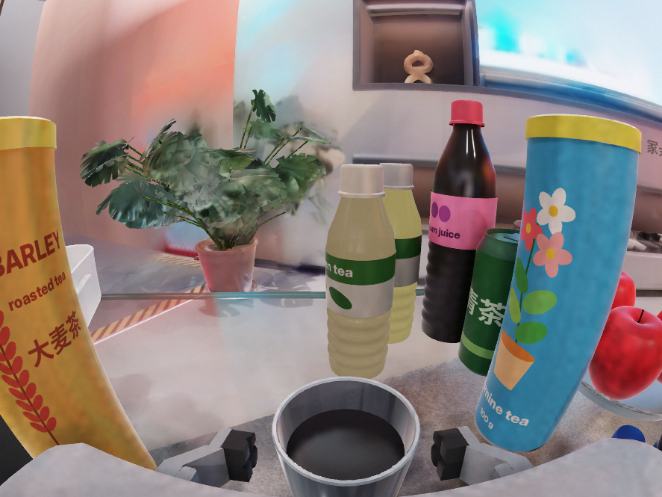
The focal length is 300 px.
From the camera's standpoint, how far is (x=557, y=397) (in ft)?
0.407

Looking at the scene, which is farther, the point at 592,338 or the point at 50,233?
the point at 592,338

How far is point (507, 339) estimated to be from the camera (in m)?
0.148

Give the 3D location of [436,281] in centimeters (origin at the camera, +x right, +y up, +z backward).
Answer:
(9.6, -3.1, -26.5)

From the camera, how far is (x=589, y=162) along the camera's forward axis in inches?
3.67

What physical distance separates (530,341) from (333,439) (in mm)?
111

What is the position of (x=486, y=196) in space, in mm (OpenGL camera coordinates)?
(129, 42, -227)

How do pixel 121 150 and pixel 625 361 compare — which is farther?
pixel 121 150

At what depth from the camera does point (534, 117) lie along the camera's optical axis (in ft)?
0.376

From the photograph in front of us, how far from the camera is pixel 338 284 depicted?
8.15 inches

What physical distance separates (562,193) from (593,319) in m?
0.066

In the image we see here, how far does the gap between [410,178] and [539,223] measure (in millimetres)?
135

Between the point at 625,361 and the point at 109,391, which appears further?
the point at 625,361

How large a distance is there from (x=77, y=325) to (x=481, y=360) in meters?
0.265

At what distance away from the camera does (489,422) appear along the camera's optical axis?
6.17 inches

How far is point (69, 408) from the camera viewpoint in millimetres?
78

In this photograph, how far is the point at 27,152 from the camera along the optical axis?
0.062 metres
